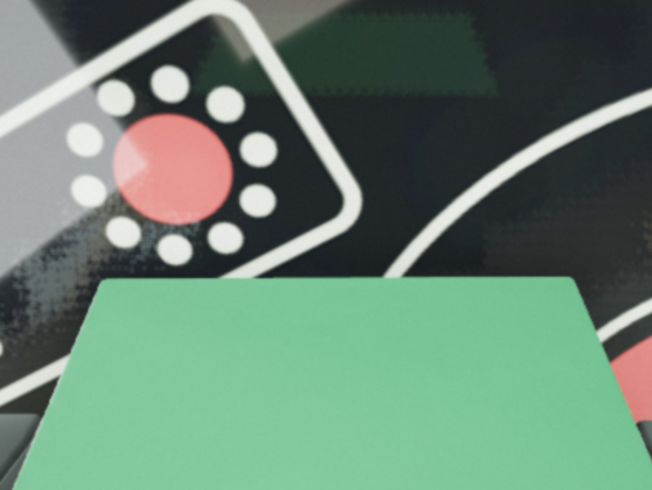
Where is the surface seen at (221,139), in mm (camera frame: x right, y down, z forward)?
(-11, -11, 99)

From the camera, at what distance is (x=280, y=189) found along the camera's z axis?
0.331 feet

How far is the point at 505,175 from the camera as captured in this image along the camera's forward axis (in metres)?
0.100

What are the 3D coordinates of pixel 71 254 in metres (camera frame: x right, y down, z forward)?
(-0.027, 0.001, 0.105)

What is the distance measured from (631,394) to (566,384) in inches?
2.02

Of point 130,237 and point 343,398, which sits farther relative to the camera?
point 130,237

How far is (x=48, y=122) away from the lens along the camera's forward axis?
0.098 m

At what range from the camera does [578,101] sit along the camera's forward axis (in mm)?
96

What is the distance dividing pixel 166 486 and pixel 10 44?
5.5cm

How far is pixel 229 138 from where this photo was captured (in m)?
0.098

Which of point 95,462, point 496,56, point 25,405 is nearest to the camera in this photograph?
point 95,462

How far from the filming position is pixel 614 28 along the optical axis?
92mm

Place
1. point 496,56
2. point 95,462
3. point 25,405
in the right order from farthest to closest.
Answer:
point 25,405, point 496,56, point 95,462

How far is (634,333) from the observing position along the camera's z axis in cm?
10.8

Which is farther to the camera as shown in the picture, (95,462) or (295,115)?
(295,115)

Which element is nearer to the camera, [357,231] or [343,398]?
[343,398]

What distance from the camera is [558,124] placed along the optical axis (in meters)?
0.097

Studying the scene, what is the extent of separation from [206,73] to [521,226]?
36 mm

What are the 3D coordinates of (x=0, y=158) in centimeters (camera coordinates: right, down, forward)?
(-3.3, -0.9, 10.0)

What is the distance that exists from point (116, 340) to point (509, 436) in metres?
0.029

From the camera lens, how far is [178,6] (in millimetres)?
92

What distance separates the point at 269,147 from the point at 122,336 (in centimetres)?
3.4
